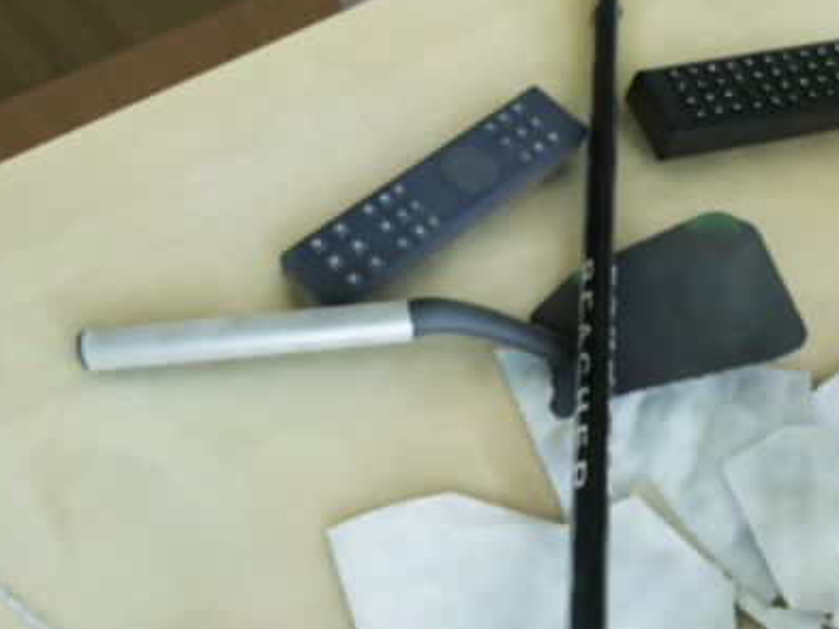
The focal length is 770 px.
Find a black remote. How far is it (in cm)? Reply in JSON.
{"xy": [356, 259], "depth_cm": 38.7}
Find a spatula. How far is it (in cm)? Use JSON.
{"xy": [728, 309], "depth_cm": 37.4}
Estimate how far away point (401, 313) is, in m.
0.361
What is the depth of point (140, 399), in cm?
37.4
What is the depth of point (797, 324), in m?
0.360
